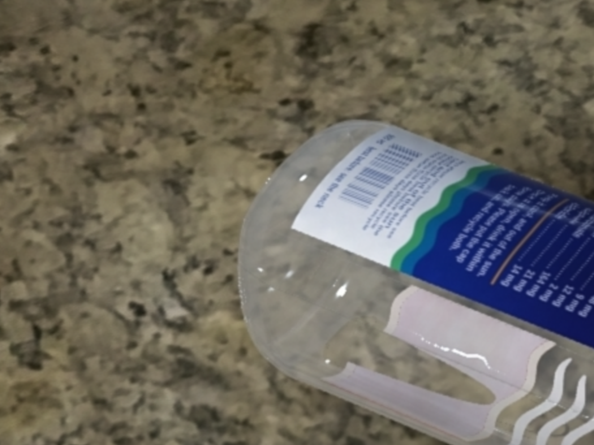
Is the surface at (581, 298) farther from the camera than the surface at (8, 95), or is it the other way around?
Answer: The surface at (8, 95).
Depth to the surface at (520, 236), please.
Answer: Around 21.0 in.
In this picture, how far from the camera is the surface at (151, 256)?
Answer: Around 25.2 in.
